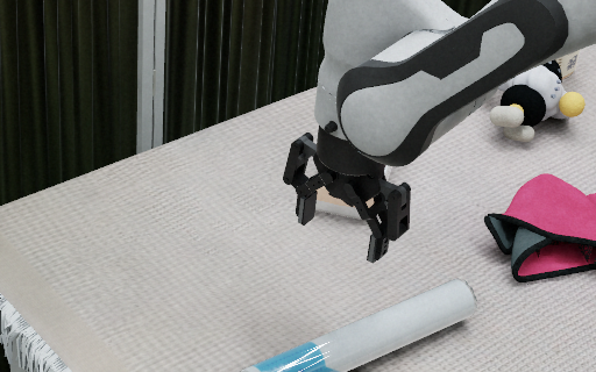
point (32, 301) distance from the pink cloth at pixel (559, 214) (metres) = 0.6
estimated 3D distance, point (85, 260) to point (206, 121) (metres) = 0.7
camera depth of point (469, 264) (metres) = 1.8
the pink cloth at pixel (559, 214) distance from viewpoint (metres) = 1.8
